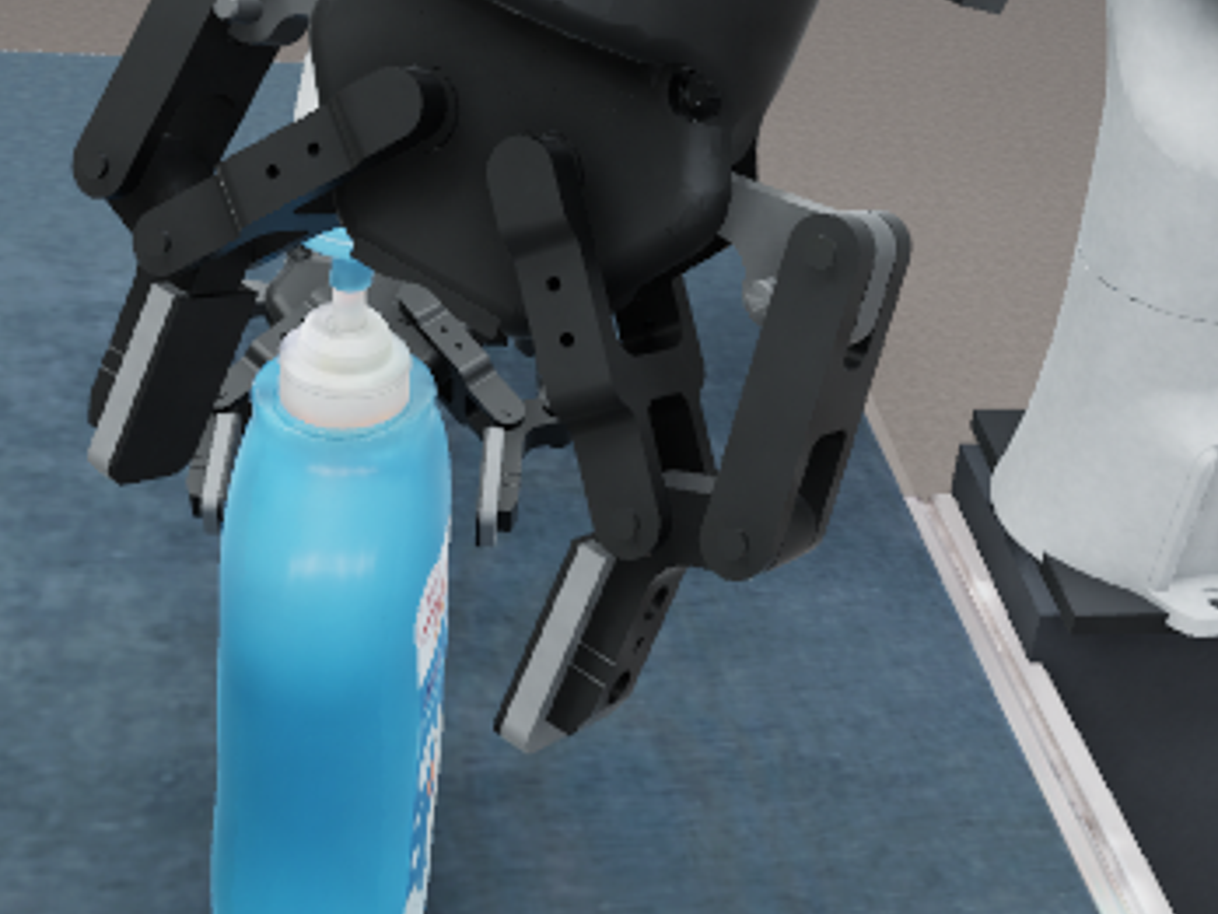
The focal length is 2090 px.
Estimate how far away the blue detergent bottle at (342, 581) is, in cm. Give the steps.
Actual size ≈ 6.9 cm
Edge pixels: (220, 577), (447, 585)
Size in pixels = √((447 − 220)² + (585 − 577)²) = 227 px
Distance = focal length × actual size ÷ size in pixels = 2090 × 6.9 ÷ 227 = 63.5 cm
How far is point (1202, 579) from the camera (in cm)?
96.7
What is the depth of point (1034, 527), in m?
0.985
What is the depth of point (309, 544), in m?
0.589
